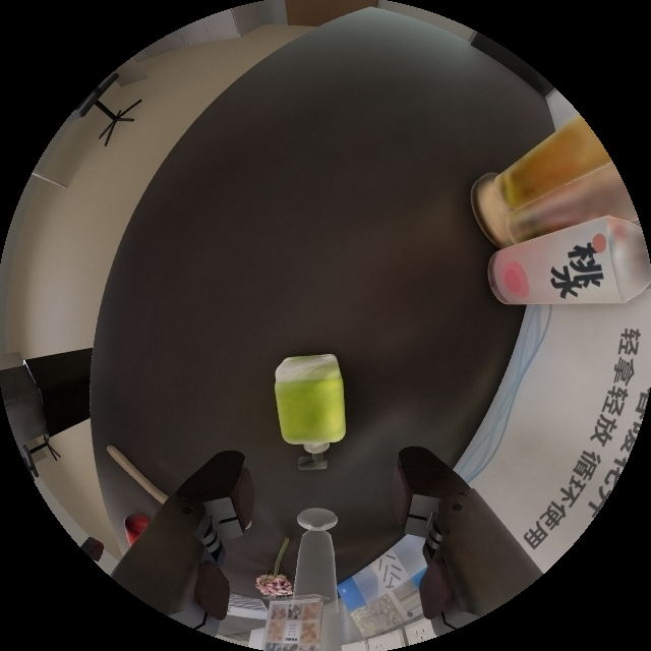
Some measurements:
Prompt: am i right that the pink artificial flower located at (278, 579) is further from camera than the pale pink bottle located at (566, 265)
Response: yep

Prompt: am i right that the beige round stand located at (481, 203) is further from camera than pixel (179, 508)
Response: yep

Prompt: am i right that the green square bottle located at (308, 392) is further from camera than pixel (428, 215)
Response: nope

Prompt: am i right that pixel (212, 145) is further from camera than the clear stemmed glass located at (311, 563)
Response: yep

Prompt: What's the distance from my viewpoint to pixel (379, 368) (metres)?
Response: 0.217 metres

